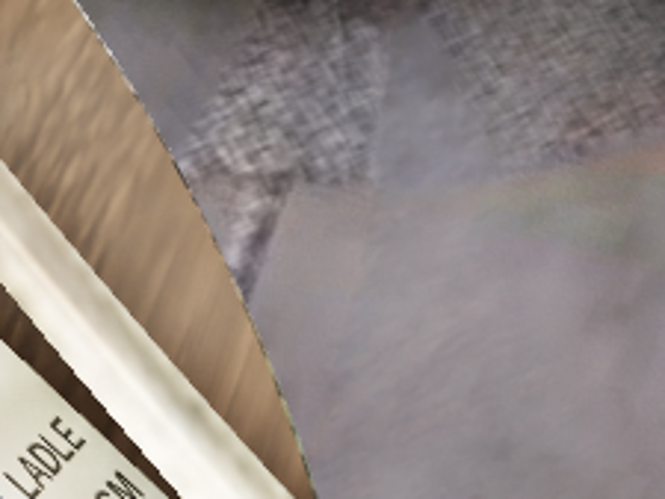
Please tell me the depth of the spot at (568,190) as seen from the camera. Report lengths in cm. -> Approximately 116.1 centimeters.
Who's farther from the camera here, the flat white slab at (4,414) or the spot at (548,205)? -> The spot at (548,205) lies farther out.
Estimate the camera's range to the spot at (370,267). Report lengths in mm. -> 1092 millimeters, roughly.
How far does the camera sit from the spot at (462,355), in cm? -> Maybe 108.7 centimeters.
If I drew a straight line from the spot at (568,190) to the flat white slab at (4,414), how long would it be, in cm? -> Around 88.8 centimeters.
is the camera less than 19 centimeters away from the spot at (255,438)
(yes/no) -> no
